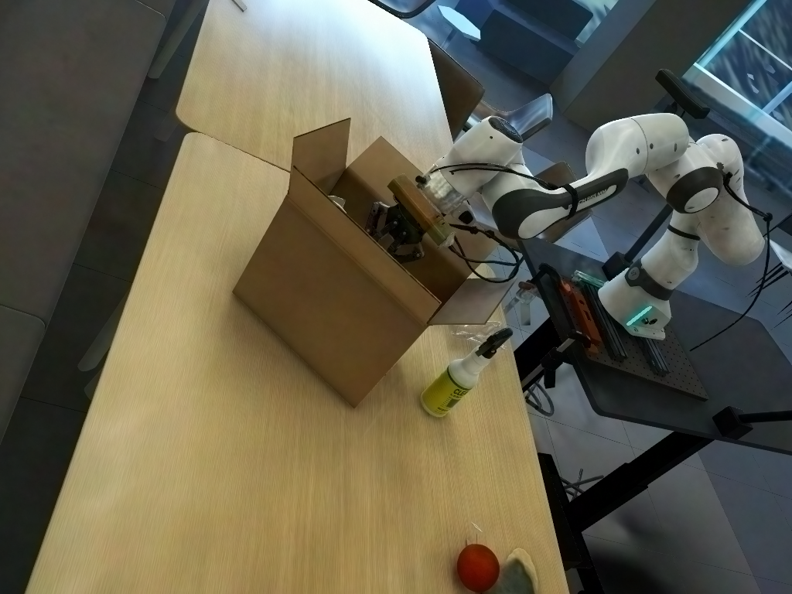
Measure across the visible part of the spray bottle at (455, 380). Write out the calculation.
Actual size: about 6.4 cm
Endpoints: (444, 369), (467, 392)
Size in the image = sqrt((467 - 444)^2 + (392 - 369)^2) = 33 px
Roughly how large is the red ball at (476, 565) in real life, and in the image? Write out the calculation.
Actual size: about 7.1 cm
Endpoints: (461, 580), (492, 551)
Size in the image = sqrt((492 - 461)^2 + (580 - 551)^2) = 42 px
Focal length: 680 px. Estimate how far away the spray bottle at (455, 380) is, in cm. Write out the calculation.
Distance = focal length * actual size / size in the image = 680 * 6.4 / 33 = 131.9 cm
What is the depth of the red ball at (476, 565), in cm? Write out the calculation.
Distance = focal length * actual size / size in the image = 680 * 7.1 / 42 = 115.0 cm
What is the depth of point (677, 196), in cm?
130.5
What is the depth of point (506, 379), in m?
1.630
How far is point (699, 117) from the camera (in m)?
1.642
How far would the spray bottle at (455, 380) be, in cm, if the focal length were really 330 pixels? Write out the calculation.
Distance = focal length * actual size / size in the image = 330 * 6.4 / 33 = 64.0 cm
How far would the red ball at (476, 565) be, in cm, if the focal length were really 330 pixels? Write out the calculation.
Distance = focal length * actual size / size in the image = 330 * 7.1 / 42 = 55.8 cm
